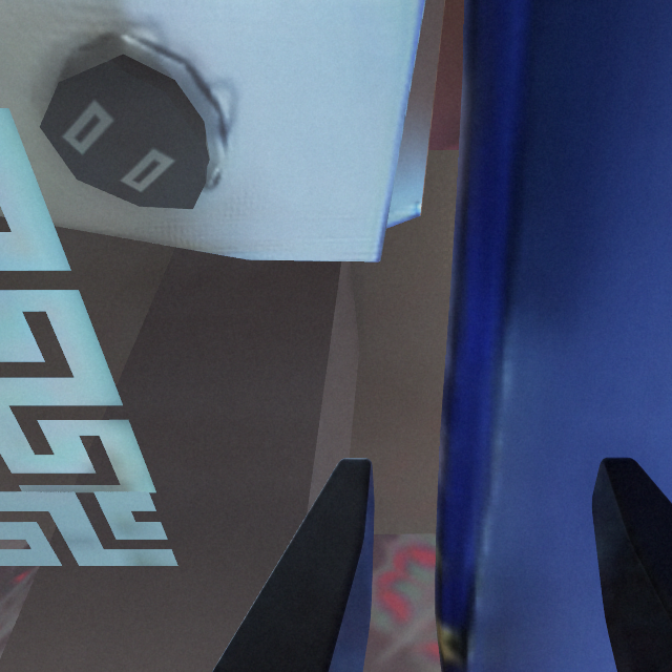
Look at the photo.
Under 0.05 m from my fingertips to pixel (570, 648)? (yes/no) No.
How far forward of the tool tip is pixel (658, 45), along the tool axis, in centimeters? Approx. 1.4 cm.
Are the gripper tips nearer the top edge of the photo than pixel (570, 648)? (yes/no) Yes.
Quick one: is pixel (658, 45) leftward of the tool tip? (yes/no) No.
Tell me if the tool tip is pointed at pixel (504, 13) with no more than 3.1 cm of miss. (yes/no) No.
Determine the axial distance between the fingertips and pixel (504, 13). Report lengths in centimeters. Approx. 1.5 cm.
